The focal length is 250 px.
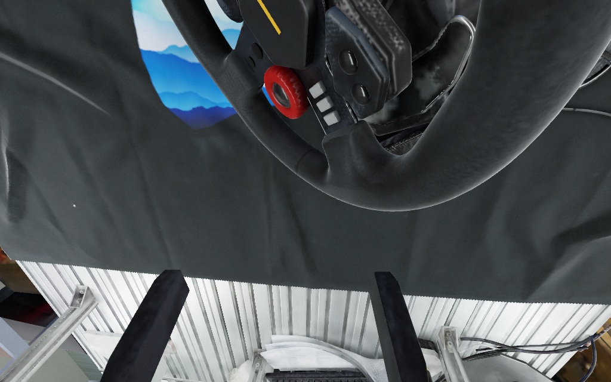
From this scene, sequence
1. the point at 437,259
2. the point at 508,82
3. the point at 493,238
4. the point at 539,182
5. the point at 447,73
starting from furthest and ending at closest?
1. the point at 437,259
2. the point at 493,238
3. the point at 539,182
4. the point at 447,73
5. the point at 508,82

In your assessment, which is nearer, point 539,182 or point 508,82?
point 508,82

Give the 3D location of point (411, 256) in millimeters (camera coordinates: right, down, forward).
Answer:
(177, 110, 417)

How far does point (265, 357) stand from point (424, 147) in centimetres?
67.3

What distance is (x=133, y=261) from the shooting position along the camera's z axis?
506 mm

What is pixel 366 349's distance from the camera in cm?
57.2

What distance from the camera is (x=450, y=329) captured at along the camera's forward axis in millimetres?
501

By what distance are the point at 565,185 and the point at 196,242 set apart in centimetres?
57.1

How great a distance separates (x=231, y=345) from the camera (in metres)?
0.63

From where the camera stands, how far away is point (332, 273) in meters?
0.46

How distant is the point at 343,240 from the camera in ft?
1.37

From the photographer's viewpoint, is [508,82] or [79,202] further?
[79,202]

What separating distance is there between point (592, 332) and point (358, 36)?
71.1 cm

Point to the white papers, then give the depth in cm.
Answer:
(274, 357), 60.7 cm

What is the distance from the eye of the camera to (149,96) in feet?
1.09

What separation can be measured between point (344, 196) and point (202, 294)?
0.48m

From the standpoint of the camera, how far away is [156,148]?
0.37m

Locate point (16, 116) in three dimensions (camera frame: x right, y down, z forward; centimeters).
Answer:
(-42.2, -10.8, 36.3)
